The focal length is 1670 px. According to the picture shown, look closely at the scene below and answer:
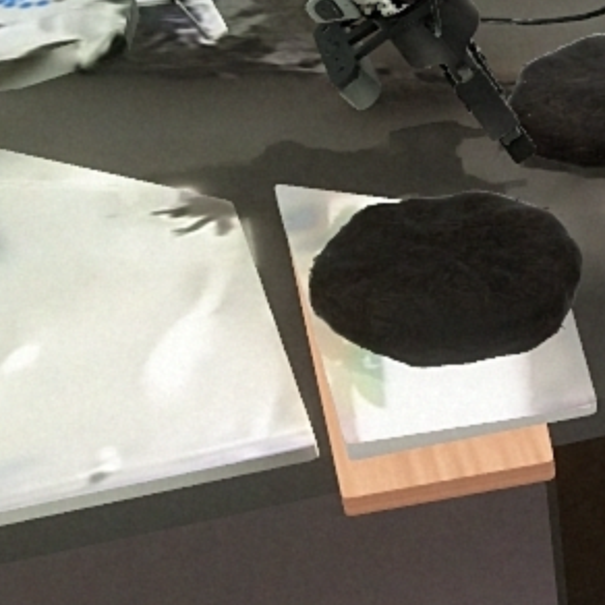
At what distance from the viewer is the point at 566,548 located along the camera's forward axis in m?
1.45

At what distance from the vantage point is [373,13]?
1343 mm

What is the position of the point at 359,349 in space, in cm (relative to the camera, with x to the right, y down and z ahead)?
(4.2, 3.4, 121.6)

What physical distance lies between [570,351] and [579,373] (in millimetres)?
27

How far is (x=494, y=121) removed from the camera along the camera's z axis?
4.460 ft

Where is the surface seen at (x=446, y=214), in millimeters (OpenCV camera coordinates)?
(110, -68, 1277)

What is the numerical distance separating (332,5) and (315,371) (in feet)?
1.09

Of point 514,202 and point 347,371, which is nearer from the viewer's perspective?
point 347,371

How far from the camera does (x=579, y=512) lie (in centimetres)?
142.9

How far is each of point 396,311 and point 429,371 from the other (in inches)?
1.92

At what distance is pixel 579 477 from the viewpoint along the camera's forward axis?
1.41 meters

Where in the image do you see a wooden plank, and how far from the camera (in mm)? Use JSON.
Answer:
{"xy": [461, 473], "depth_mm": 1110}

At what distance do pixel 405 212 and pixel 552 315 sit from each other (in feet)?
0.56

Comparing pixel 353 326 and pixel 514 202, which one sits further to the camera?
pixel 514 202

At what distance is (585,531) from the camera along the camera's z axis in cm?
144.2

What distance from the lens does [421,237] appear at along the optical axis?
1.25 m

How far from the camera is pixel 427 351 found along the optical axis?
116.3cm
